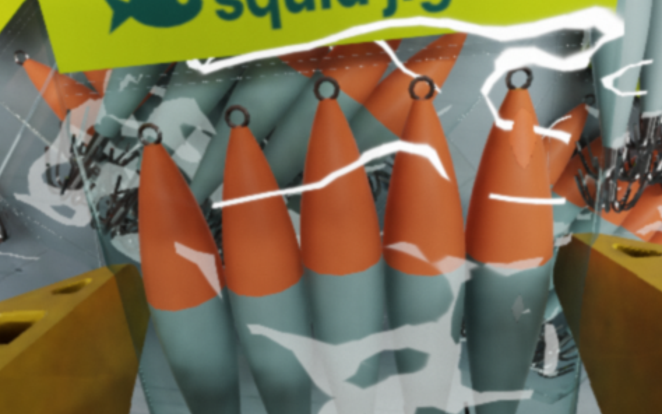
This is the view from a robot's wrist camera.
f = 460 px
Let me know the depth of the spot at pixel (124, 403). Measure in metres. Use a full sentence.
The distance from the camera to the spot at pixel (124, 403) is 0.092 metres.
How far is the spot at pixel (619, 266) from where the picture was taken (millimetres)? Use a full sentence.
The estimated depth of the spot at pixel (619, 266) from the camera is 77 millimetres.
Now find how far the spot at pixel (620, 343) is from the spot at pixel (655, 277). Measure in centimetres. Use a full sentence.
The distance separating the spot at pixel (655, 277) and the spot at pixel (620, 343) is roughly 1.4 centimetres.
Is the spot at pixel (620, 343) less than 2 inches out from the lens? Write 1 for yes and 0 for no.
0
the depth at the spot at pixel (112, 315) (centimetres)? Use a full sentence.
The z-distance from the camera to the spot at pixel (112, 315) is 8.8 centimetres.
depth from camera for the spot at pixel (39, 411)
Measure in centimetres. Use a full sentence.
The range from the camera to the spot at pixel (39, 411) is 6.8 centimetres.
